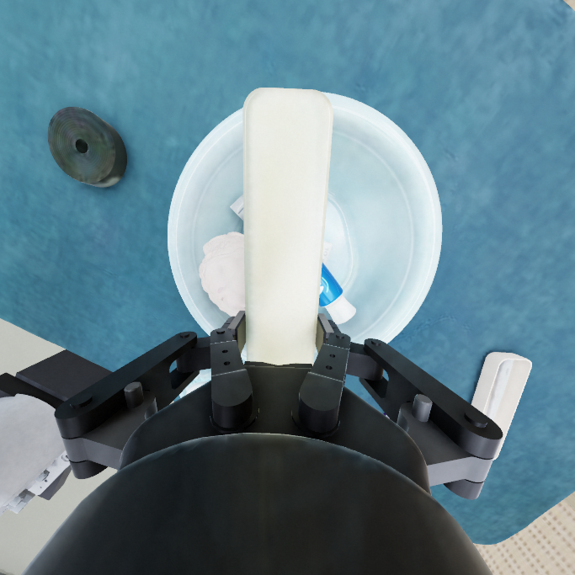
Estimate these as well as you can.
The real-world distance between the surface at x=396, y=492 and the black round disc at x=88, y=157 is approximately thirty-seven centimetres.
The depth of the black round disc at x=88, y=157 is twenty-three centimetres.
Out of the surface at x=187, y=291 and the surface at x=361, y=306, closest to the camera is the surface at x=187, y=291.
